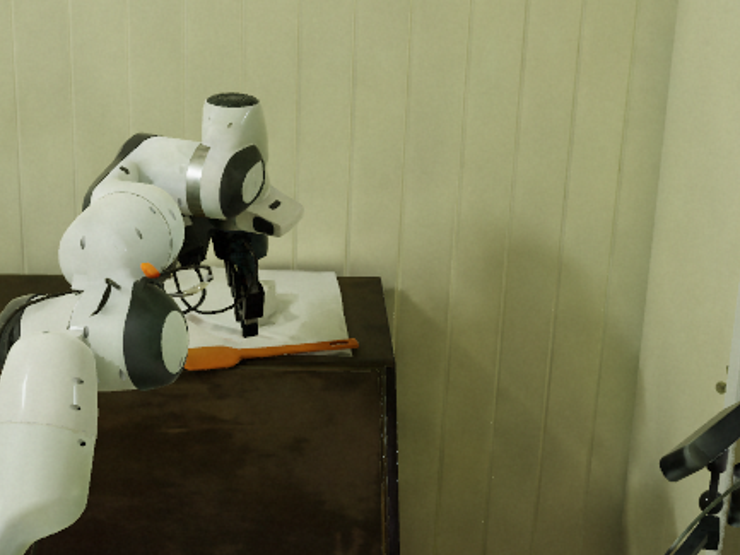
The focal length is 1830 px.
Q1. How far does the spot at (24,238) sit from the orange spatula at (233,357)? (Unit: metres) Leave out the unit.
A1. 0.44

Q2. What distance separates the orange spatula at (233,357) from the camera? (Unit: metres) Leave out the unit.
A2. 2.60

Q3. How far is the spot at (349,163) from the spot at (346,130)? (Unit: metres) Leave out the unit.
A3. 0.05

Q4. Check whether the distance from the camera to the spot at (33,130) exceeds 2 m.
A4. yes

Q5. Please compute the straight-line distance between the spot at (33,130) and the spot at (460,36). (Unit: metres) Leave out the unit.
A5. 0.65

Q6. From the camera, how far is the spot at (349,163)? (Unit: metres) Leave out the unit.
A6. 2.81

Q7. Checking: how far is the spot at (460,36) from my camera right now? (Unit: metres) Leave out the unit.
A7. 2.73

